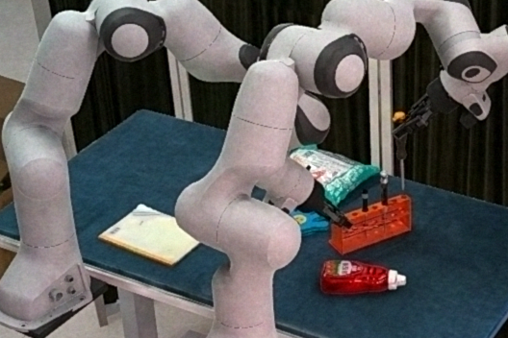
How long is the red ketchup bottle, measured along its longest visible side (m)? 0.18 m
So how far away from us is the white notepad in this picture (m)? 2.89 m
